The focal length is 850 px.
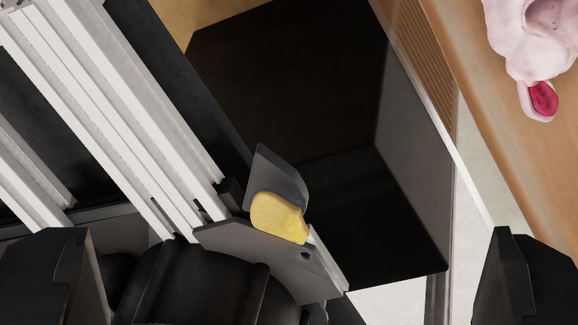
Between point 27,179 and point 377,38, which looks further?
point 377,38

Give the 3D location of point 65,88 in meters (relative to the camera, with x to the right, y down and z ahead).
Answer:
(-0.097, -0.032, 0.373)

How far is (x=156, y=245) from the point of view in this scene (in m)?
0.43

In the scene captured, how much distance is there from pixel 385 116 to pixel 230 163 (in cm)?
28.7

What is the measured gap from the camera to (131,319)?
396 mm

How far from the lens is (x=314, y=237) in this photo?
1.327 ft

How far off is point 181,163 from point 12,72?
0.340 feet

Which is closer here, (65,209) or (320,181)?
(65,209)

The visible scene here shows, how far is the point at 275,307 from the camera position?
1.358 ft

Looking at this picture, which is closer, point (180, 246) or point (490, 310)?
point (490, 310)

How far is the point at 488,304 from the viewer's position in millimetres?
111

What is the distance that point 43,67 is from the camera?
0.36 metres

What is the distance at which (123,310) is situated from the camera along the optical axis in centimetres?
40.9

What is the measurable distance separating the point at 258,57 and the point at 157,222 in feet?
1.51

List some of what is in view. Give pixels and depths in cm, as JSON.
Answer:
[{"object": "pink toy animal", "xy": [519, 30], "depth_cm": 28.6}]

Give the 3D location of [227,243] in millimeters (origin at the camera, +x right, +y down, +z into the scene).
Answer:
(-30, 39, 410)

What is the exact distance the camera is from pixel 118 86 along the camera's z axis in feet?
1.18

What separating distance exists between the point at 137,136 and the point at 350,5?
492 mm
